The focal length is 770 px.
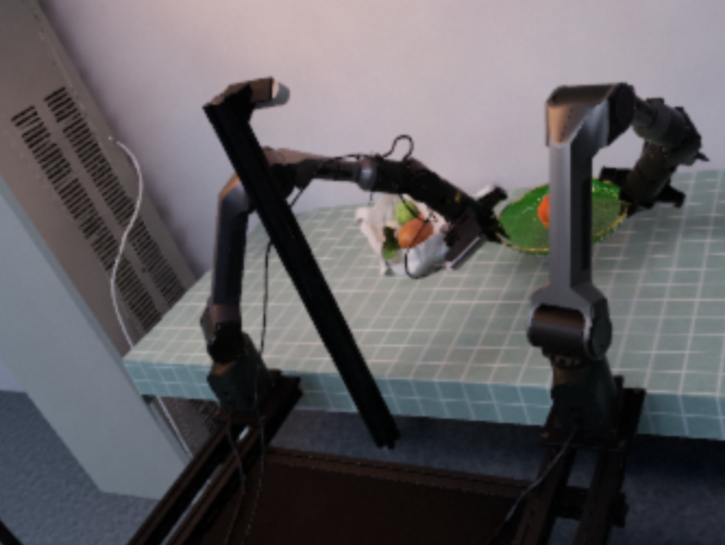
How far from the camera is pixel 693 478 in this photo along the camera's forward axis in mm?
1796

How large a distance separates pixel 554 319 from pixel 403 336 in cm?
44.9

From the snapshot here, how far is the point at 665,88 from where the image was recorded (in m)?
1.382

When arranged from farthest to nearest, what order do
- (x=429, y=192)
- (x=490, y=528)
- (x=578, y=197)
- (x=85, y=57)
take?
(x=85, y=57)
(x=429, y=192)
(x=490, y=528)
(x=578, y=197)

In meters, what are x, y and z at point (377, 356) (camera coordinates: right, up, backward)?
(0.029, -0.145, -1.363)

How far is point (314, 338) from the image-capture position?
58.34 inches

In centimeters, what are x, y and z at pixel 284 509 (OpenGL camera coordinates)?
(-11.4, -34.9, -117.7)

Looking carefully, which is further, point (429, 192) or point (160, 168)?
point (160, 168)

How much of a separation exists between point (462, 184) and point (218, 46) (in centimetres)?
64.2

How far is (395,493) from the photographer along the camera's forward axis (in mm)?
1117

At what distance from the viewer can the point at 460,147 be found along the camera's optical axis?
1.658m

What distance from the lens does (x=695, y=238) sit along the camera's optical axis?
1.291 metres

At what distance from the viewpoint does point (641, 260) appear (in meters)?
1.300

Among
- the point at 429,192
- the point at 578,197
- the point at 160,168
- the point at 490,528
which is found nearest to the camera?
the point at 578,197

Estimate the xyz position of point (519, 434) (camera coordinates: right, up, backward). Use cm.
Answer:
(43.1, -44.0, -211.3)

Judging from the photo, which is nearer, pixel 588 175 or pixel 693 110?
pixel 588 175

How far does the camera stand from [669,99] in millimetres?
1391

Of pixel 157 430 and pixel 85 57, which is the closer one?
pixel 85 57

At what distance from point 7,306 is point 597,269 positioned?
1.571 m

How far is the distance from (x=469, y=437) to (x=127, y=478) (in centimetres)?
107.6

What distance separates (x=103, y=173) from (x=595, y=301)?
1.468 meters

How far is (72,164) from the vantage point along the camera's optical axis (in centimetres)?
193.3

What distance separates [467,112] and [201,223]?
917 millimetres
